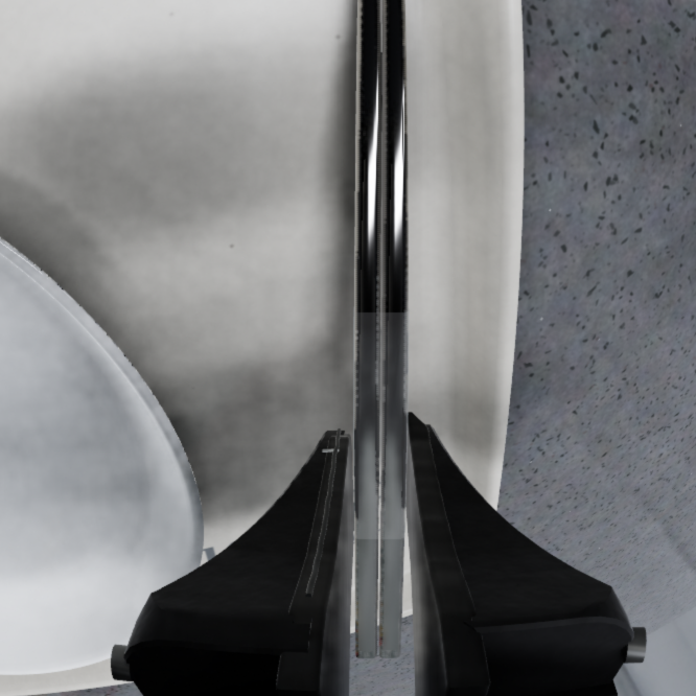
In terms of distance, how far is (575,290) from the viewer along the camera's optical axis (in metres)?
0.144

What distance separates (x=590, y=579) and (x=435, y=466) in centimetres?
4.2

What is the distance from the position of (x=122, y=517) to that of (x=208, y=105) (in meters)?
0.113

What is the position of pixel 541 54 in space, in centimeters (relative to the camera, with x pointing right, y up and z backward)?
(4.4, 6.9, -10.3)

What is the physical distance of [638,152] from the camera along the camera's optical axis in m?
0.122

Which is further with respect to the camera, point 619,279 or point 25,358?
point 619,279

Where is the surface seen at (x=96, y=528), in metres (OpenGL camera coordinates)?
(-0.076, -0.053, -0.138)

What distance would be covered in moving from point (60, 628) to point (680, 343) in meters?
0.255

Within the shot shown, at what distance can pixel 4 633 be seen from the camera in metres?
0.145

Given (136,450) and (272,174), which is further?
(136,450)

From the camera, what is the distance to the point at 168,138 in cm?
9.4

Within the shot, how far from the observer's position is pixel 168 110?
0.299 ft

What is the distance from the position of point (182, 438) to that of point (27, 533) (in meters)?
0.062

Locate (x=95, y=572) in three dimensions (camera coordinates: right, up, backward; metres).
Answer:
(-0.085, -0.072, -0.147)

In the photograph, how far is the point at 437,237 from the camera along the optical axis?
0.121 m

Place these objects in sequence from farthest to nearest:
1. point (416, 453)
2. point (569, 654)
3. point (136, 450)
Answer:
point (136, 450), point (416, 453), point (569, 654)

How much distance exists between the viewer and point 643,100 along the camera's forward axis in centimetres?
11.4

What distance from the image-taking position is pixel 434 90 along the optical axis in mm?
101

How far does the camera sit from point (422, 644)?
7.1 centimetres

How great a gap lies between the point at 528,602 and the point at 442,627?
11mm

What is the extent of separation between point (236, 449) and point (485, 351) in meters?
0.073

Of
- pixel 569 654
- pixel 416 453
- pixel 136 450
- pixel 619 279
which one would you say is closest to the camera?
pixel 569 654
